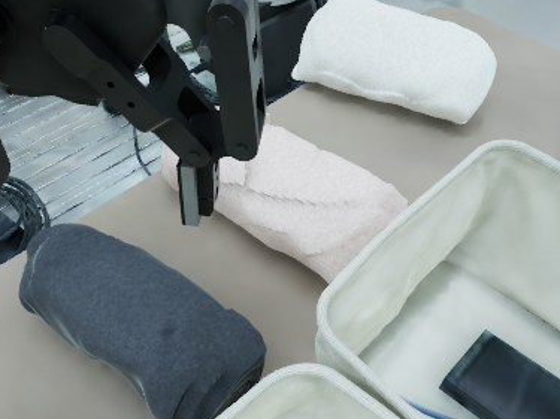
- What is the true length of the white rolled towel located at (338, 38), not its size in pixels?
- 21.1 cm.
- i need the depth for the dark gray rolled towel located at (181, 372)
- 34.3 cm.
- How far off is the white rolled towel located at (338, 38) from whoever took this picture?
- 58.7 cm.
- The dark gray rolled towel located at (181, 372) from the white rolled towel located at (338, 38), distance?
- 41.6 cm.
